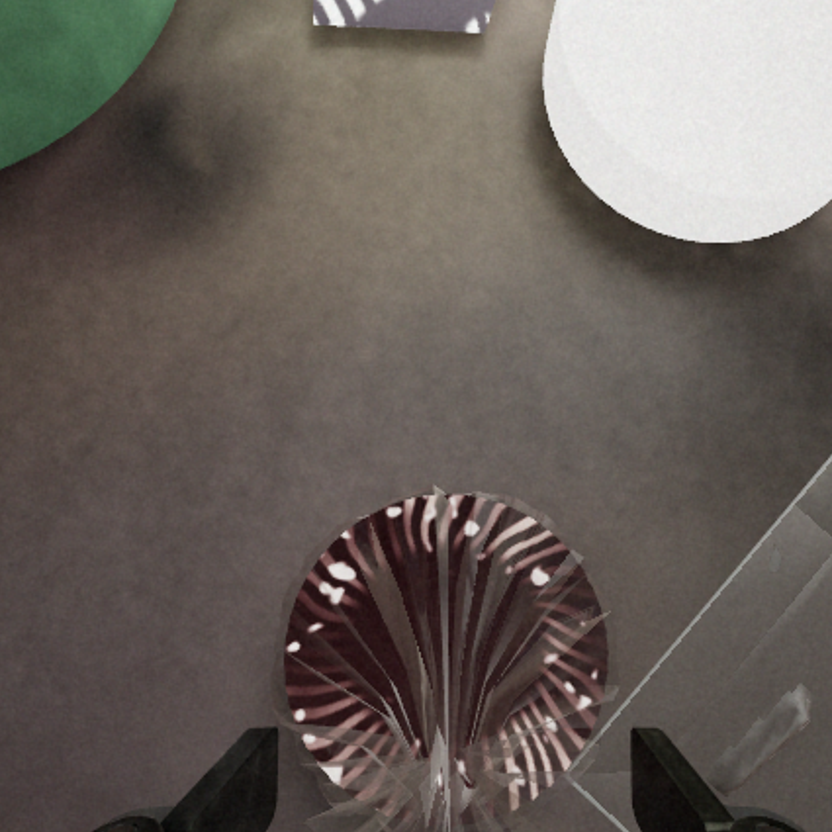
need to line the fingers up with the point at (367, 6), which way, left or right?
Should be left.
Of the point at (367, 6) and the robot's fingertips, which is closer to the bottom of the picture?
The robot's fingertips are nearer the bottom of the picture than the point at (367, 6).
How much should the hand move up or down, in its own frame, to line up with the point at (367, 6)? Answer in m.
Shift 0.371 m up.
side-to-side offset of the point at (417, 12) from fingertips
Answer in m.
Looks like 0.026 m to the left.
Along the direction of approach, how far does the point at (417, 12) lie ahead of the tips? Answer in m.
Approximately 0.136 m.
